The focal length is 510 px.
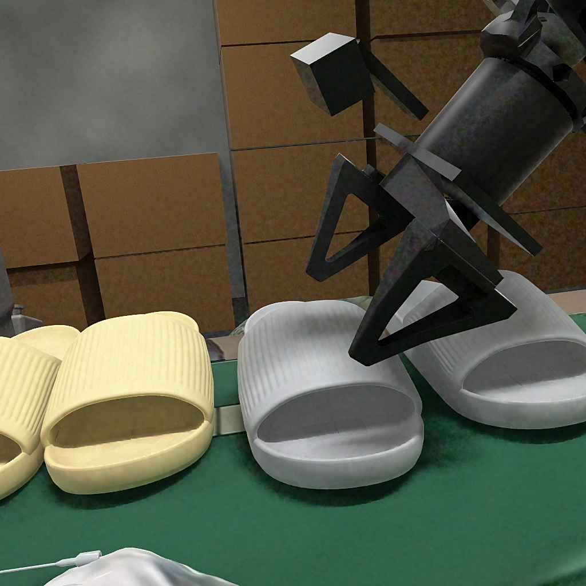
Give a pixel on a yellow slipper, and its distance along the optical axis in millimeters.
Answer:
(109, 395), 302 millimeters

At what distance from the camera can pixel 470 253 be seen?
219 millimetres

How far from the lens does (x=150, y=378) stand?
312 mm

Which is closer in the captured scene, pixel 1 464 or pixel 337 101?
pixel 337 101

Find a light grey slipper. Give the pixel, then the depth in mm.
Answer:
(339,422), 320 mm

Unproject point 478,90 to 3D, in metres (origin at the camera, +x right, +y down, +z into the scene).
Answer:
(0.090, -0.098, 0.246)

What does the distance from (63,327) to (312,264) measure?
289mm

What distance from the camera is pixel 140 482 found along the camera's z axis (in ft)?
0.916

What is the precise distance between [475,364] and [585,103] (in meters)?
0.161

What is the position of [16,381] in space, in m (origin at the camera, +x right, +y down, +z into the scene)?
(-0.176, 0.057, 0.323)

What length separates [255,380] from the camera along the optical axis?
0.305m

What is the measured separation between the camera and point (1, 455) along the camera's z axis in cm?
31.8

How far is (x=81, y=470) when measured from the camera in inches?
10.60

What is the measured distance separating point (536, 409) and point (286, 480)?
150 mm

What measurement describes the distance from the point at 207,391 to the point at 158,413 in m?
0.046

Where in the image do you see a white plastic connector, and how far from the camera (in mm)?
(84,557), 175 mm

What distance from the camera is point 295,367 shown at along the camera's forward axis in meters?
0.299

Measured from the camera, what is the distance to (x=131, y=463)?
272 millimetres

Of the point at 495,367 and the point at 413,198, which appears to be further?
the point at 495,367

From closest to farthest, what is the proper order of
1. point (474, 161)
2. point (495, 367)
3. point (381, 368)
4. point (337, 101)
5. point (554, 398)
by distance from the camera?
point (337, 101)
point (474, 161)
point (381, 368)
point (554, 398)
point (495, 367)
